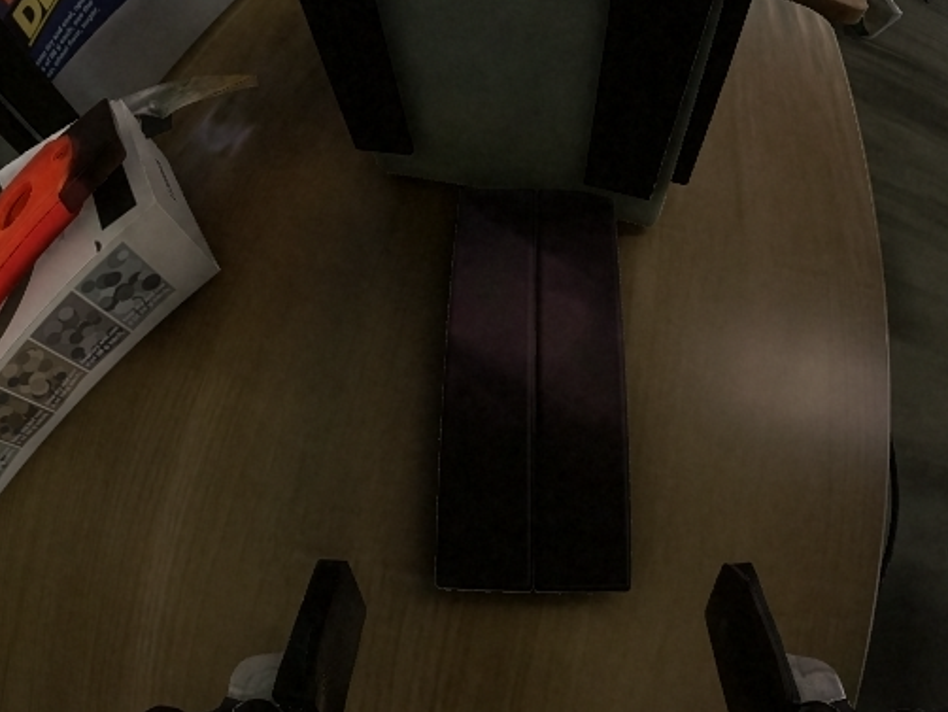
The gap from the gripper tips to the dark block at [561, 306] is around 9 cm.
From the end effector fingertips to the surface at [448, 165] it is 17 cm.
To center on the surface at [440, 27], the arm must translate left.
The surface at [816, 603] is located 12 cm from the end effector's fingertips.
